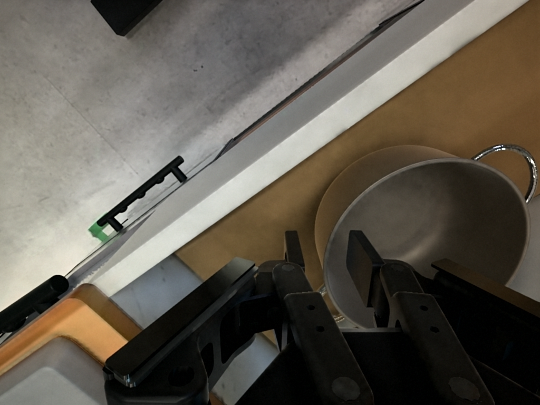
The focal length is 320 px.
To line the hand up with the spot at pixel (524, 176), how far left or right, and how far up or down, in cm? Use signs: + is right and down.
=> [15.8, -1.9]
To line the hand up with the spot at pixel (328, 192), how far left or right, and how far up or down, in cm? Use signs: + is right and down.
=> [1.0, -1.8]
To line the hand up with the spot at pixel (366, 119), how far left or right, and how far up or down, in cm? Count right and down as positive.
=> [3.7, -6.0]
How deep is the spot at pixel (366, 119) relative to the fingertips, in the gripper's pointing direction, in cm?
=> 6.4
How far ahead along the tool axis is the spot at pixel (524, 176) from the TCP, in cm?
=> 7.2
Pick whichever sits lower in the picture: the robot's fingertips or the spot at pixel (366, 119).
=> the robot's fingertips
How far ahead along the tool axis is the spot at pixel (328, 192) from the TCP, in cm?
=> 4.0
